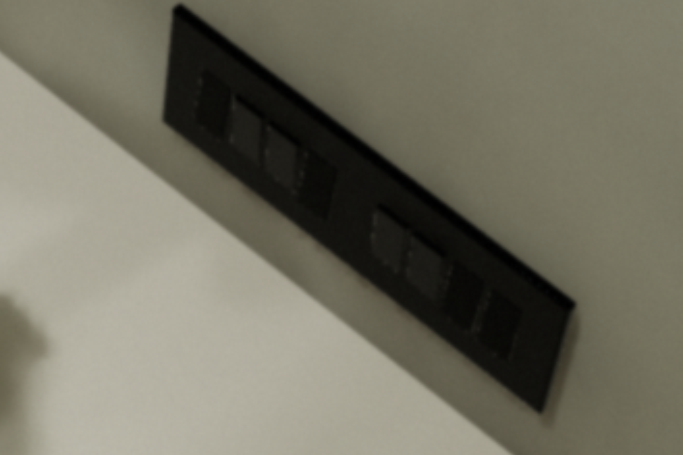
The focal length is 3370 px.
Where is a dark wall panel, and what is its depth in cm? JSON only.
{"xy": [374, 194], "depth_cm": 171.6}
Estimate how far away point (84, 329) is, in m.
1.824
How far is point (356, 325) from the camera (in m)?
1.824
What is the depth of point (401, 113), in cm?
166.6
